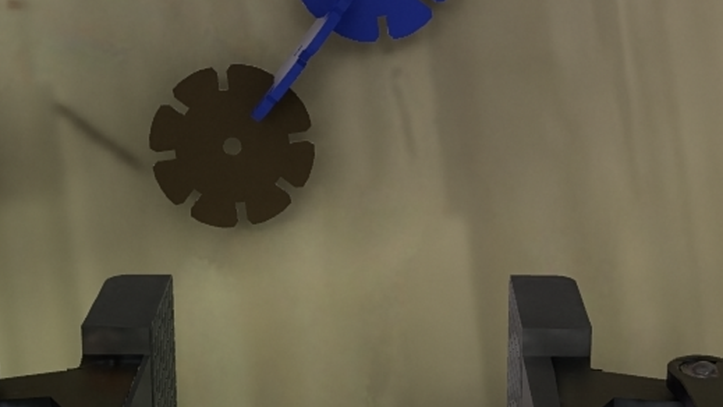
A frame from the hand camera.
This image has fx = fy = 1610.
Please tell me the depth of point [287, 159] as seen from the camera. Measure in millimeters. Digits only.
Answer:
318
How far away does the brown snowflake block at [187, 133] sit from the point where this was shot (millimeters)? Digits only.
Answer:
316
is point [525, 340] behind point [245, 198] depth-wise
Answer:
No.
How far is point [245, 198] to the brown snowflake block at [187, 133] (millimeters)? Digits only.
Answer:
17
